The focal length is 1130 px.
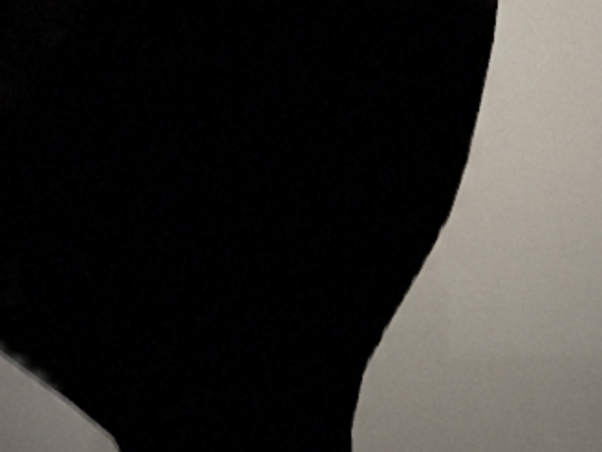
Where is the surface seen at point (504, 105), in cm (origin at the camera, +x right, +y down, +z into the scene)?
(0.6, -0.4, 3.4)

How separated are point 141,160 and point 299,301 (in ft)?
0.083

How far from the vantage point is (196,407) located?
0.139 m

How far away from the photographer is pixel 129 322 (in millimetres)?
138

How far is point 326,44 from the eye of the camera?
134 millimetres

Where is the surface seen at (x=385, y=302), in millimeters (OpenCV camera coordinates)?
(10, 9, 138)

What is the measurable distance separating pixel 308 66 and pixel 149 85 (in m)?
0.019

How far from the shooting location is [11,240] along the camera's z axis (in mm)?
134

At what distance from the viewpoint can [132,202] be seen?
136mm

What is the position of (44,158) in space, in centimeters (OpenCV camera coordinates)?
(-3.1, -0.8, 13.5)

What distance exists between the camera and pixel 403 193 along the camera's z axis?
0.136m

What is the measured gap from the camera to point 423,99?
13.5 cm

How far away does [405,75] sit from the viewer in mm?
135

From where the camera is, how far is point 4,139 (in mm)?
127
